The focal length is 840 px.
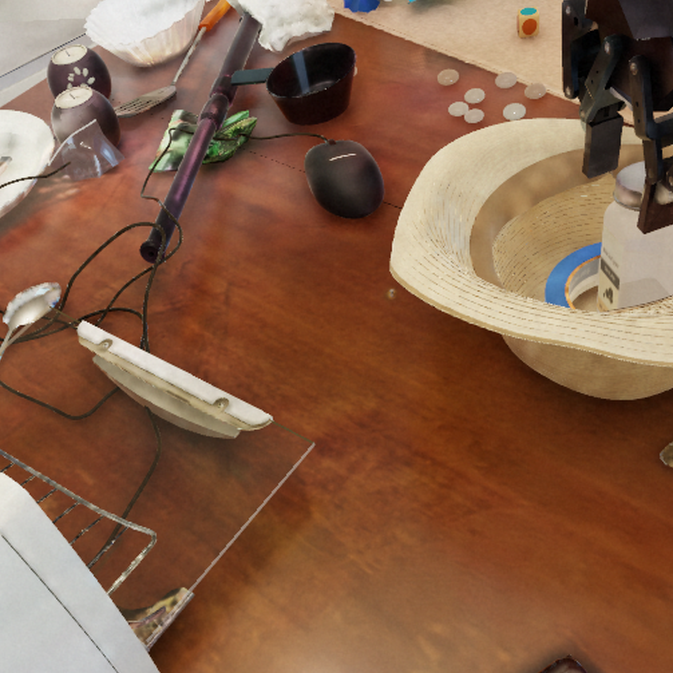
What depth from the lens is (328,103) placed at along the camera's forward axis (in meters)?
0.848

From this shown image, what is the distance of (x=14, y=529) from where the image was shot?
0.317 metres

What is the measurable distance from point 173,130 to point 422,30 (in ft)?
0.993

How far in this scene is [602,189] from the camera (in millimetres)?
645

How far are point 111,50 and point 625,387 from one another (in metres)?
0.714

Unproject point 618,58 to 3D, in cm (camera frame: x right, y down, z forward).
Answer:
(15.2, -14.9, 48.8)

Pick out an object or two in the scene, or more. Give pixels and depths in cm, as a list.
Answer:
- black computer mouse (341, 167): 75.2 cm
- white fluted container (162, 31): 96.0 cm

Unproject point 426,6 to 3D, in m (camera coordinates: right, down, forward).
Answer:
(0.099, -0.371, 1.011)

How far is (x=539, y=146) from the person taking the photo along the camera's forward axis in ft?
2.047

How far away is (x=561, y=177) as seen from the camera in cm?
61.0

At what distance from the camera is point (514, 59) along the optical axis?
2.946ft

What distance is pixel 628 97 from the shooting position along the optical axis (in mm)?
497

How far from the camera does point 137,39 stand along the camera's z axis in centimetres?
106.5

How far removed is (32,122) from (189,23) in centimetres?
21.9
